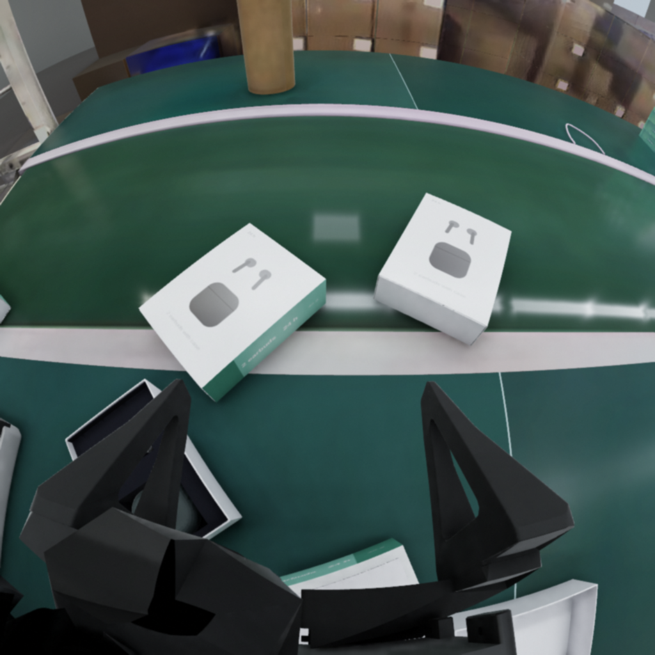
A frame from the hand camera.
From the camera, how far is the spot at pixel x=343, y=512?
approx. 217 millimeters
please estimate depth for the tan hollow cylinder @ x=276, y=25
approx. 392 millimeters
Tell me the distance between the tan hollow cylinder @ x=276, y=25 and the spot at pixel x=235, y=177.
approx. 306 millimeters
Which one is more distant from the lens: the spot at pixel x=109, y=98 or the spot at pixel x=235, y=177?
the spot at pixel x=109, y=98
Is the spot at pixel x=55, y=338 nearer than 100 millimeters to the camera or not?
no
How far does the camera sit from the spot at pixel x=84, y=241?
approx. 345 millimeters
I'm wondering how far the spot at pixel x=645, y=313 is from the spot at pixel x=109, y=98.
approx. 1160 millimeters
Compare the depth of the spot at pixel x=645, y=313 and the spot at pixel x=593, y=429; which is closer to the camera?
the spot at pixel x=593, y=429
